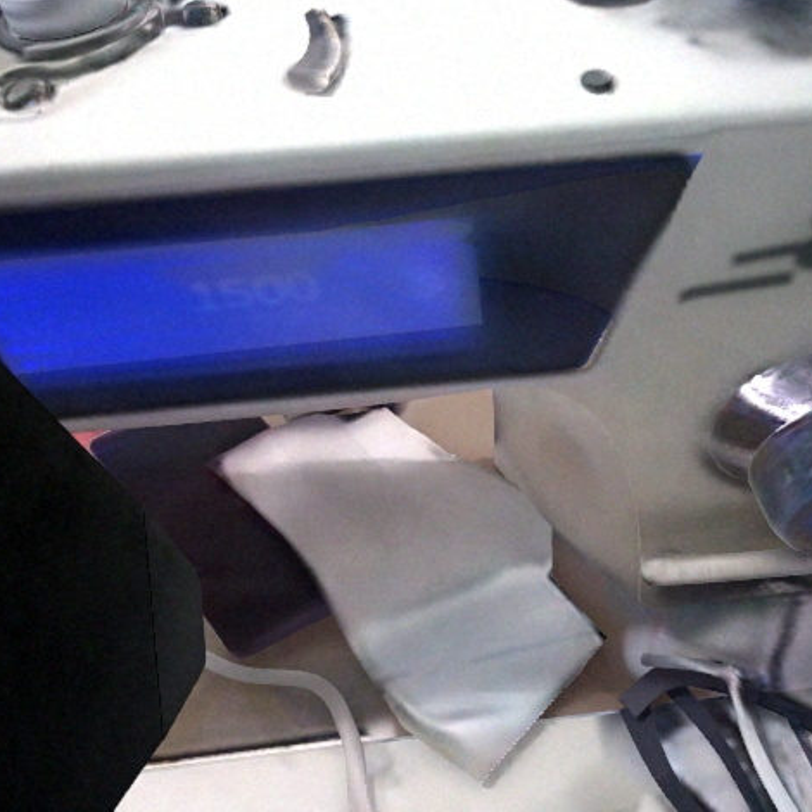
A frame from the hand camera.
What is the separation between the fingertips and the cloth scrap at [405, 596]? Say it as you would aloud. Twenty-three centimetres.
Measured only along the gripper's pointing direction, how far away from the fingertips is the light grey lever? Say it as you would aloud. Fifteen centimetres.
Measure the gap from the fingertips to the black straps. Say it as you would aloud. Twenty-two centimetres.
If I want the jaws centered on the light grey cord at [358, 762] vertically in the wrist view, how far up or down do I go? Say it as you would aloud. Fourteen centimetres down.
